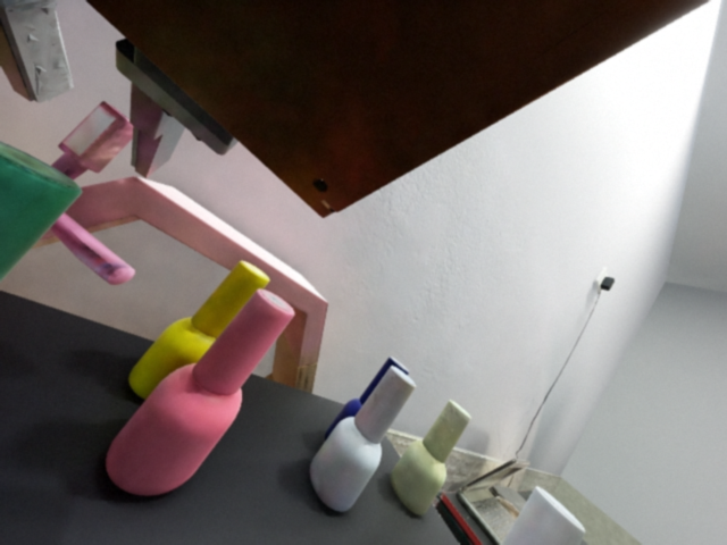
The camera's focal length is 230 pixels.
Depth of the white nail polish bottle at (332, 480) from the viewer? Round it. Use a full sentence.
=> The white nail polish bottle at (332, 480) is at a depth of 0.12 metres.
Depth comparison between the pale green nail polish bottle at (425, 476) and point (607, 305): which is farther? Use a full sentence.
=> When the pale green nail polish bottle at (425, 476) and point (607, 305) are compared by camera distance, the farther is point (607, 305).
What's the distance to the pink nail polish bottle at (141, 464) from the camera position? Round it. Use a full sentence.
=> The pink nail polish bottle at (141, 464) is at a depth of 0.07 metres.
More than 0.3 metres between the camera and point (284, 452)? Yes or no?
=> no
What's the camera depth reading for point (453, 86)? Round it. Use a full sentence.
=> The distance from the camera to point (453, 86) is 0.04 metres.
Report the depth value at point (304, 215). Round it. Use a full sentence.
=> Along the camera's viewing axis, point (304, 215) is 0.28 metres out.
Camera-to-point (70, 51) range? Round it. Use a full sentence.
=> Seen from the camera, point (70, 51) lies at a depth of 0.17 metres.
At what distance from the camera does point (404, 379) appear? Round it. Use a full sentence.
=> The estimated depth of point (404, 379) from the camera is 0.13 metres.
